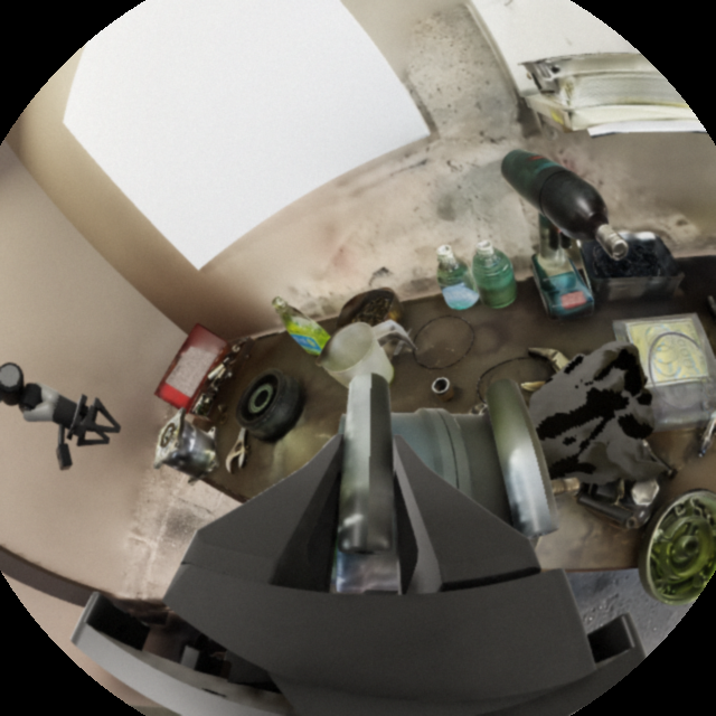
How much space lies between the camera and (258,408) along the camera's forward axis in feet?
1.67

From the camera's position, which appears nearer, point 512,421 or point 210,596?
point 210,596

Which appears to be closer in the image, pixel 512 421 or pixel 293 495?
pixel 293 495

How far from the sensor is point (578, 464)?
0.18 metres

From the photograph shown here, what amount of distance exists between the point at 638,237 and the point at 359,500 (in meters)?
0.52

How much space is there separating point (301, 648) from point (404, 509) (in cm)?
7.1

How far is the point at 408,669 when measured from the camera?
0.02 m

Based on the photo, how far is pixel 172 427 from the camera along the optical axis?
527 millimetres

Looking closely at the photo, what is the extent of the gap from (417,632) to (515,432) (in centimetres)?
10.3

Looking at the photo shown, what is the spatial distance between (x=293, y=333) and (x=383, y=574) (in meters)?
0.46

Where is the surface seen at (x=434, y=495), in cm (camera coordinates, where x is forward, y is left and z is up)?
(6.1, -1.8, -3.2)

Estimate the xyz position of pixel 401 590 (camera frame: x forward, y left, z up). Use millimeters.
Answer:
(71, -14, -76)

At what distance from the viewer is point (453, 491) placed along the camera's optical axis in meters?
0.06

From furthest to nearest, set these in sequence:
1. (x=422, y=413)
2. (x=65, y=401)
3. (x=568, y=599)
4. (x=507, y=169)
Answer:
1. (x=65, y=401)
2. (x=507, y=169)
3. (x=422, y=413)
4. (x=568, y=599)

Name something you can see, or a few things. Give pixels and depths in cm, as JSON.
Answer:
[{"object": "yellow green bottle", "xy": [304, 330], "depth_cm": 50.4}, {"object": "white measuring jug", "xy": [356, 345], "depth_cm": 45.6}, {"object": "red box", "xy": [199, 342], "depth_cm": 79.5}, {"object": "crumpled rag", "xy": [583, 417], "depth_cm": 19.4}, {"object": "cordless drill", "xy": [545, 177], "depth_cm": 19.3}]

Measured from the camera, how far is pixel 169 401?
69.3 centimetres

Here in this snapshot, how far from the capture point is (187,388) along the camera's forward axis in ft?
2.42

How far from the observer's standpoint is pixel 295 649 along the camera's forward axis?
26 millimetres
